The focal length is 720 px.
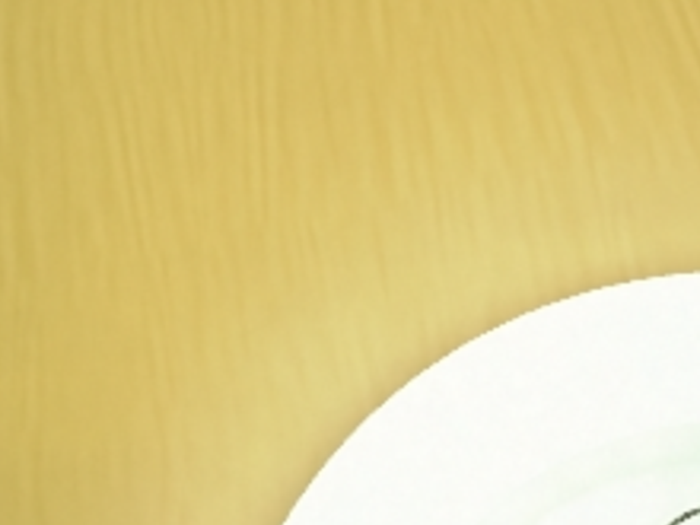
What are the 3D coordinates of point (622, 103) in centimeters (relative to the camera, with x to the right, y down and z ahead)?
(7.3, -4.2, 19.2)

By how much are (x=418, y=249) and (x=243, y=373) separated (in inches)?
2.20

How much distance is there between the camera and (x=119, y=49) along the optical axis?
248 millimetres

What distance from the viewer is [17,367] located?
21.6cm

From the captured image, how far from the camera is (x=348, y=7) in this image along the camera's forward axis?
0.754ft

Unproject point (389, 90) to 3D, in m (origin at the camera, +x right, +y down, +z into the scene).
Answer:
(0.013, -0.047, 0.215)

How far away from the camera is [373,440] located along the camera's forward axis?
157 mm

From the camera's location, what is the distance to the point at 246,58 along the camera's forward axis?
0.766 feet

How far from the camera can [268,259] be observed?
0.675 feet

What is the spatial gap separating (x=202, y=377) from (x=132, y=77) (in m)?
0.097

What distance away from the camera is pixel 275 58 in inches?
9.07

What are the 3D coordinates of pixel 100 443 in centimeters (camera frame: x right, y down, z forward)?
(-6.3, 4.9, 19.9)

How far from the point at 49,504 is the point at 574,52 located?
0.601 feet

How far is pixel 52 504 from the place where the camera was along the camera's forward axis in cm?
19.7

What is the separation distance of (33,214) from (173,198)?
4.2 cm

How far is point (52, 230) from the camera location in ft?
0.754

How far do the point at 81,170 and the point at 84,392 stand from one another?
67mm

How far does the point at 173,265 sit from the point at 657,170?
13.2 cm
